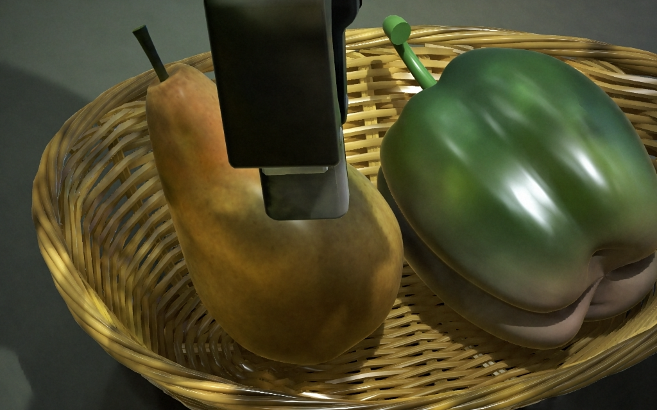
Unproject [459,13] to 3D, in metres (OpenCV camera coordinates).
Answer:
(0.050, -0.074, 0.869)

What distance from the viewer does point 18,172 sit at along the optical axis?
0.793 m

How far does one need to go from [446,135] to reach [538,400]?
0.286 feet

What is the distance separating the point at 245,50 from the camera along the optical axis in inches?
20.40

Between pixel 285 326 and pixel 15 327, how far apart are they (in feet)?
0.344

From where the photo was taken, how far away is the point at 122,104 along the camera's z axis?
2.379 feet

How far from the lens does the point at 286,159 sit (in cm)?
54.3

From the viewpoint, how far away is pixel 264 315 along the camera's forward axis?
67.8 cm

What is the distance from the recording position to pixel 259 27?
51.3cm

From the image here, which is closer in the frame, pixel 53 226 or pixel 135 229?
pixel 53 226

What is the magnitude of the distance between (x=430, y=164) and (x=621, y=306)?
7.8 cm

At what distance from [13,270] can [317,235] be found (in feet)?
0.440

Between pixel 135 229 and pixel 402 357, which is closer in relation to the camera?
pixel 402 357

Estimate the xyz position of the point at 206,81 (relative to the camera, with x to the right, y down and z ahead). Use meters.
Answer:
(-0.036, -0.037, 0.677)

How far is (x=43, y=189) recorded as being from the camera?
2.254 feet

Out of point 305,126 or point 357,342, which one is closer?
point 305,126

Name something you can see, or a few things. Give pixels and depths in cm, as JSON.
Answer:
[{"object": "dark green pepper", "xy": [570, 215], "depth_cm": 68.2}]

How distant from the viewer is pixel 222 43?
51.7 cm
